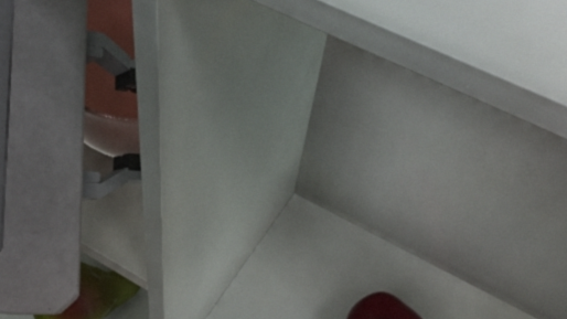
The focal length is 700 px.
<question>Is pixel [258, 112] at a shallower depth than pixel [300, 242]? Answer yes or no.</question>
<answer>yes</answer>
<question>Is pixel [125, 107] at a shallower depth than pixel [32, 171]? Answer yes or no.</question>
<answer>no</answer>
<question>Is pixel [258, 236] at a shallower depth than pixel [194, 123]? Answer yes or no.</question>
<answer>no</answer>
